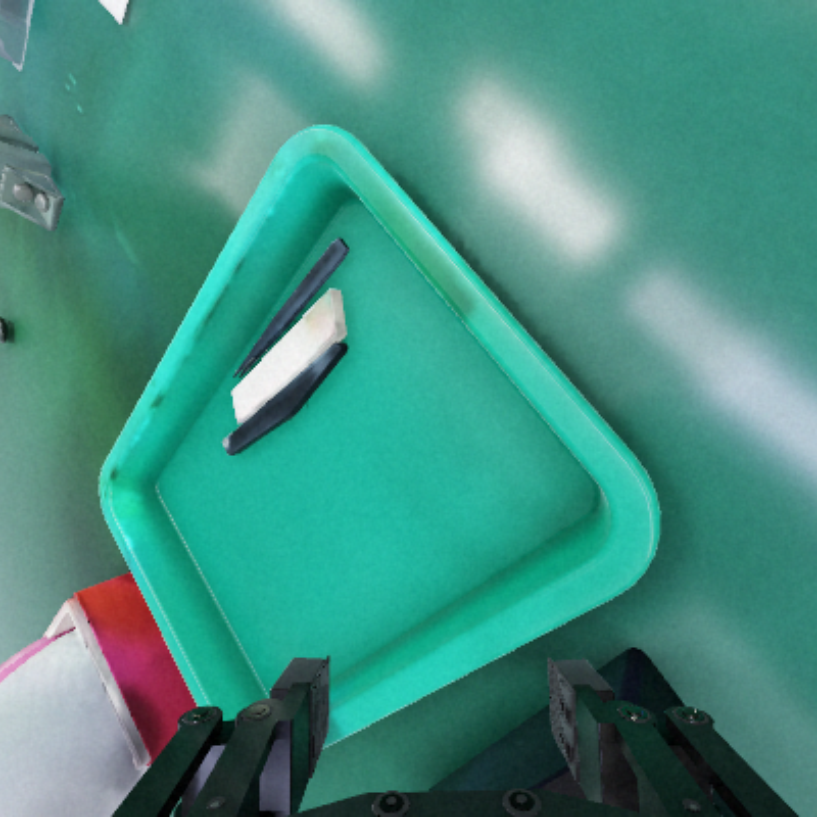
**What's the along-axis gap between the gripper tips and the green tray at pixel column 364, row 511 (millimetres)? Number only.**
102

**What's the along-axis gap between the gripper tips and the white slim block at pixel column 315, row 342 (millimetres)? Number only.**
86

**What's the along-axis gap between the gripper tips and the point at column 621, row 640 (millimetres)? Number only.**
55

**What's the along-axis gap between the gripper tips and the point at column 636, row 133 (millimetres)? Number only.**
14

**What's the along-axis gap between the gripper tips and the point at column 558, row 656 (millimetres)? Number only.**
70

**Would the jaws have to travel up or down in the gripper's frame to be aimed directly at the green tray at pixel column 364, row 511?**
up

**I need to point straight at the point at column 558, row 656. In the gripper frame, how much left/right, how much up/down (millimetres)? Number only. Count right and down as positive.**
[50, 19]

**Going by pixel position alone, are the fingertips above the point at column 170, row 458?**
no

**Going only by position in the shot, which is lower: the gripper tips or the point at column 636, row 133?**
the gripper tips

